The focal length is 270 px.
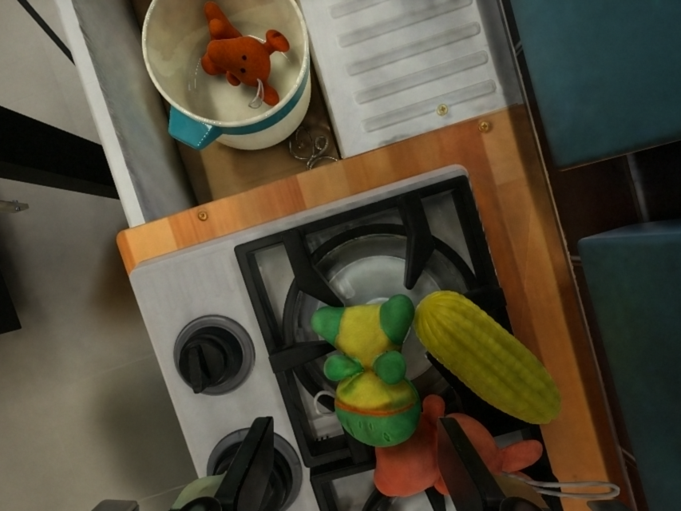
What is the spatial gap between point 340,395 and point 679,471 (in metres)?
0.14

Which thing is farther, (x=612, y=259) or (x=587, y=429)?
(x=587, y=429)

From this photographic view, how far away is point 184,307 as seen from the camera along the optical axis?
0.17m

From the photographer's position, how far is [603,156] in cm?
9.4

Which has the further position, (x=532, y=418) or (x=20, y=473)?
(x=20, y=473)

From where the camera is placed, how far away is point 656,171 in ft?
0.35

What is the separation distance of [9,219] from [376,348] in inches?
46.39

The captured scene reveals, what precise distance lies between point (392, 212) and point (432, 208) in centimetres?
2.4

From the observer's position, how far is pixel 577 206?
14.8 centimetres

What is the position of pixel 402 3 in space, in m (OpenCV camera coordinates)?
(0.040, -0.157, 0.166)

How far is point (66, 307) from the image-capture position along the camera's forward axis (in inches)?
31.32

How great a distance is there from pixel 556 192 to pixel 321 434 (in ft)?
0.68

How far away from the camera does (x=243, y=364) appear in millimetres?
164

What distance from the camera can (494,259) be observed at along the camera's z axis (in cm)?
17.1

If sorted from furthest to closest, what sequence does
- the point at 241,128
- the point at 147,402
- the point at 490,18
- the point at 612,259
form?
1. the point at 147,402
2. the point at 241,128
3. the point at 490,18
4. the point at 612,259

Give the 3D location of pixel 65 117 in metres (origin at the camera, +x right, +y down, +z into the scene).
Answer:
(-0.764, -0.385, 0.768)

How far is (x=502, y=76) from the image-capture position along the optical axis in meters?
0.17
